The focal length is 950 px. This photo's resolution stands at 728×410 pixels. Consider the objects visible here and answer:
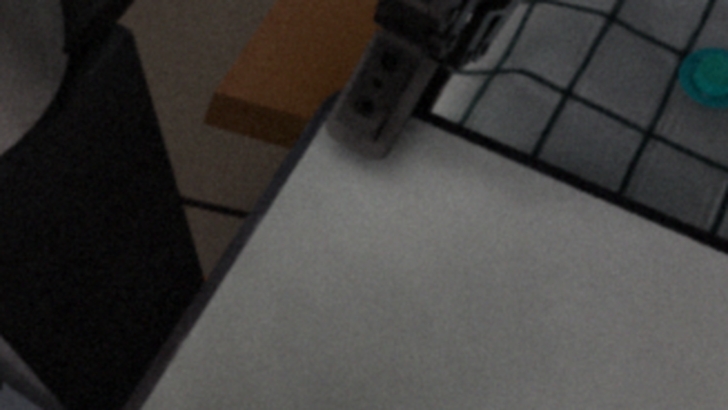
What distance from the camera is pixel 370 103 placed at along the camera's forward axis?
0.991ft

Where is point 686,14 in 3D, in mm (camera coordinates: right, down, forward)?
(149, -89, 452)

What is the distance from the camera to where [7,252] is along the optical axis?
0.437 m

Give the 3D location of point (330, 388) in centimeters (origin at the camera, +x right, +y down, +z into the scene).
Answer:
(-1.0, 5.2, 27.4)

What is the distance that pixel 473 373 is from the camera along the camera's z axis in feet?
0.909

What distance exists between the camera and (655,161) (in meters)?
0.417

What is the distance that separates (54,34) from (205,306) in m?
0.189

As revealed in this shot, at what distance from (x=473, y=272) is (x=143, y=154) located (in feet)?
0.917

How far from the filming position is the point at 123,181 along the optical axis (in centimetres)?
51.2

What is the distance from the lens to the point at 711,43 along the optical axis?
445mm

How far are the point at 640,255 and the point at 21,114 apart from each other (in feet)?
0.841

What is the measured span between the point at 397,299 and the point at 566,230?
57 mm

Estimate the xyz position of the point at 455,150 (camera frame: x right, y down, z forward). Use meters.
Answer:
(0.029, -0.018, 0.311)

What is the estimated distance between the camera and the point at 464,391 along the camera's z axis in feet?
0.902

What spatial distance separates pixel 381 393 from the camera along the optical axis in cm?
27.4

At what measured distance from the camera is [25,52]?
38.8cm

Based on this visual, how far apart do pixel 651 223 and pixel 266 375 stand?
0.126 m
